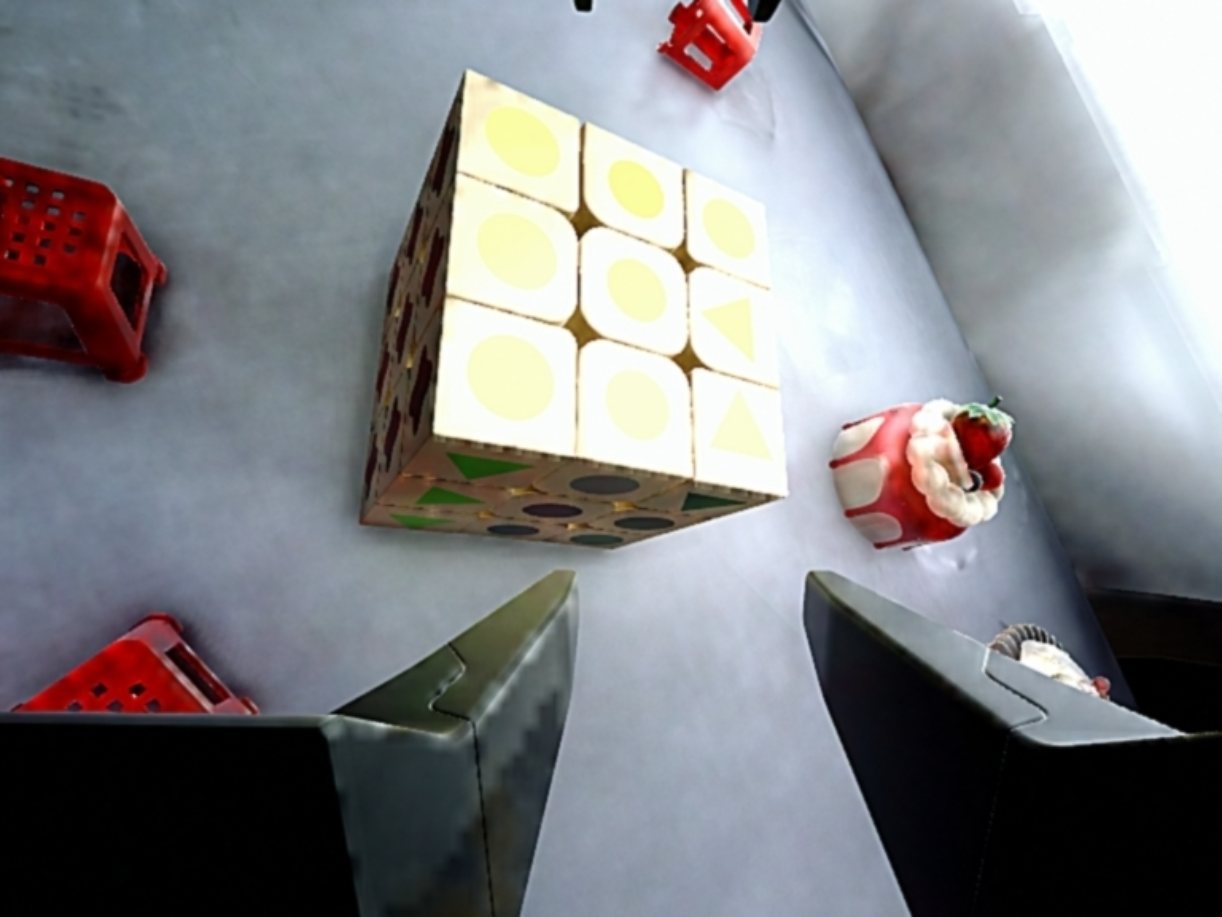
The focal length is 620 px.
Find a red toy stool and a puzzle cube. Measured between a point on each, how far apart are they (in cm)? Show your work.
Red toy stool: at (177, 691), depth ≈ 12.2 cm
Puzzle cube: at (559, 373), depth ≈ 12.8 cm
Offset across the image ≈ 9.8 cm
Depth offset = 12.8 − 12.2 = 0.6 cm
Distance = √(offset across the image² + depth offset²) = √(9.8² + 0.6²) = 9.8 cm
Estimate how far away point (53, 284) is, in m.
0.13
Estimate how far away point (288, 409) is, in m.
0.18
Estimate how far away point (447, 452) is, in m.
0.12
